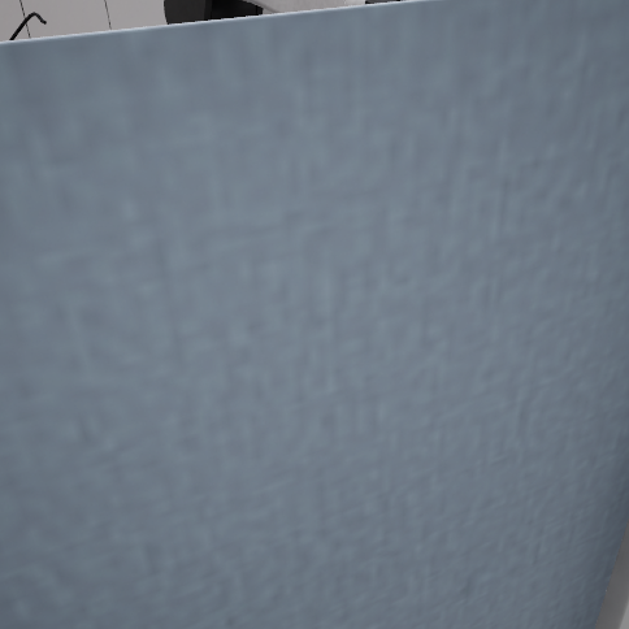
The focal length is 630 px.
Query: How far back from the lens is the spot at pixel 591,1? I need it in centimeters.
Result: 24.9 centimeters
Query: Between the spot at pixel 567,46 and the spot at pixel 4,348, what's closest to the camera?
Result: the spot at pixel 4,348
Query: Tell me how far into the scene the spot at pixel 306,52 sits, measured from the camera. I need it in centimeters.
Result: 21.2 centimeters
